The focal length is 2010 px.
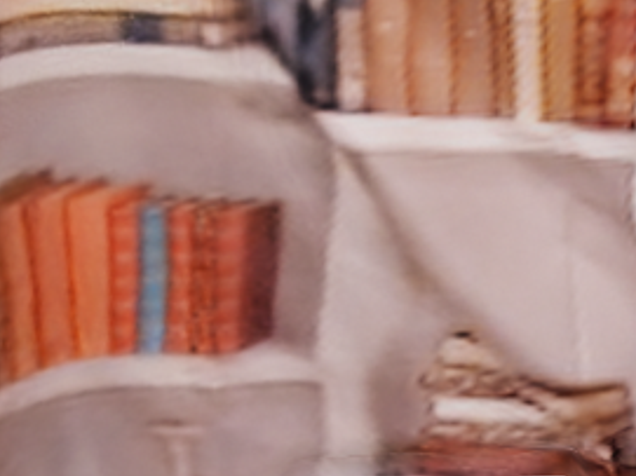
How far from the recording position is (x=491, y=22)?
109.4cm

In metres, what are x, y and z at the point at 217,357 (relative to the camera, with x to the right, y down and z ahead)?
(-0.061, 0.072, 1.220)

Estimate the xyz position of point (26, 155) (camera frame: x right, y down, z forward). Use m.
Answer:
(-0.158, -0.045, 1.115)

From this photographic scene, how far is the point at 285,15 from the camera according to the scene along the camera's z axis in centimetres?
110.1

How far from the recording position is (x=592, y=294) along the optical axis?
1166 mm

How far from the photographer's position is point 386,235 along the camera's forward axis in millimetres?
1162

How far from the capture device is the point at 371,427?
4.082 feet

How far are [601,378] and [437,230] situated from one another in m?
0.134

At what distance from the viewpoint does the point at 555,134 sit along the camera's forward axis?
1128 millimetres

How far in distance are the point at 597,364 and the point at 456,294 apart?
9.3cm

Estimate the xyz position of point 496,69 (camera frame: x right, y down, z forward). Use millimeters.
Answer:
(98, -93, 1110)

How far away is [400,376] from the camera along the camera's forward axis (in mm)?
1219

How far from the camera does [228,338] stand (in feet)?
3.985

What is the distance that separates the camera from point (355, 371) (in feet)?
4.023
